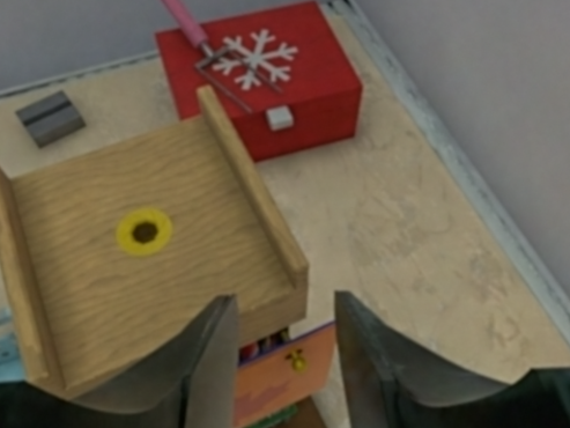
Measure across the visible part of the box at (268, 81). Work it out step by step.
Physical size ≈ 22.5 cm
Endpoints: (174, 105), (350, 61)
Apparent size = √((350 - 174)² + (105 - 61)²) = 181 px
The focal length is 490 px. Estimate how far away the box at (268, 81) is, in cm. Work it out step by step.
Distance from the camera = focal length × physical size / apparent size = 490 × 22.5 / 181 = 60.9 cm
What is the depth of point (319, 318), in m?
0.564
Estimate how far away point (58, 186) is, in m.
0.227
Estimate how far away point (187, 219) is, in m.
0.220
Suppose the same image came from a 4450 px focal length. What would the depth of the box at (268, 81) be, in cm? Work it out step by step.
Distance from the camera = focal length × physical size / apparent size = 4450 × 22.5 / 181 = 553.2 cm
